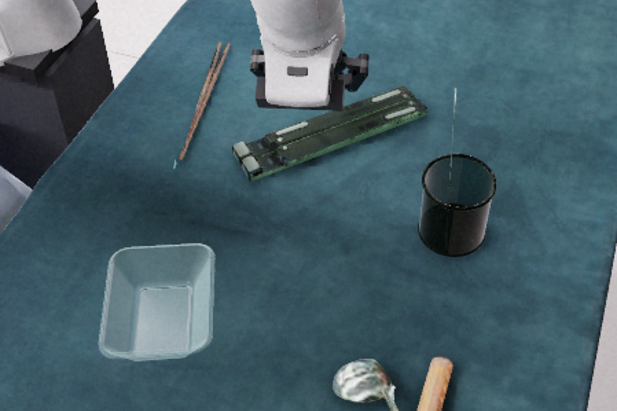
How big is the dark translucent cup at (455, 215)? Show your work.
True size ≈ 12.6 cm
Edges: (452, 256), (461, 154)
Size in pixels = √((461 − 452)² + (256 − 154)²) = 102 px
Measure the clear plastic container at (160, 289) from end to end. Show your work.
True size ≈ 11.6 cm
Edges: (104, 302), (214, 302)
Size in pixels = 214 − 104 = 110 px
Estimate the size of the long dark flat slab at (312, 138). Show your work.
True size ≈ 26.9 cm
Edges: (239, 164), (420, 100)
Size in pixels = √((420 − 239)² + (164 − 100)²) = 192 px
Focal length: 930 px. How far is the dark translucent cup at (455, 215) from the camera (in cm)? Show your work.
Distance from the camera = focal length × true size / size in pixels = 930 × 12.6 / 102 = 114.9 cm
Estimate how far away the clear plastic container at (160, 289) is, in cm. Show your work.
Distance from the camera = focal length × true size / size in pixels = 930 × 11.6 / 110 = 98.1 cm
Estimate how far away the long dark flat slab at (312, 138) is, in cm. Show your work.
Distance from the camera = focal length × true size / size in pixels = 930 × 26.9 / 192 = 130.3 cm
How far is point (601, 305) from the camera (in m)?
1.114
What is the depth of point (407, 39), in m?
1.433
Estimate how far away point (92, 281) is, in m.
1.078
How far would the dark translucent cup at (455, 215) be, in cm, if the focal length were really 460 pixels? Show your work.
Distance from the camera = focal length × true size / size in pixels = 460 × 12.6 / 102 = 56.8 cm
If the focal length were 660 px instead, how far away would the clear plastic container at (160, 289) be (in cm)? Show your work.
Distance from the camera = focal length × true size / size in pixels = 660 × 11.6 / 110 = 69.6 cm
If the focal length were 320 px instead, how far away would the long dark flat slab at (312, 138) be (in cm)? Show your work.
Distance from the camera = focal length × true size / size in pixels = 320 × 26.9 / 192 = 44.8 cm
